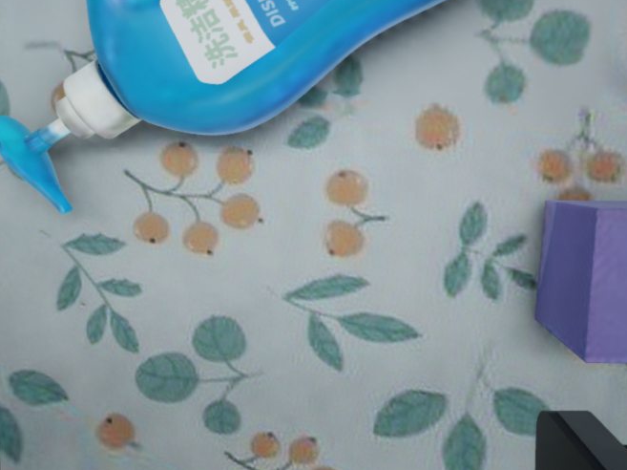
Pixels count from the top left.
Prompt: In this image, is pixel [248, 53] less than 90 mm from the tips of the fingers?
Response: nope

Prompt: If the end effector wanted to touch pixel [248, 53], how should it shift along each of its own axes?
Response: left 32 mm, up 99 mm and forward 159 mm

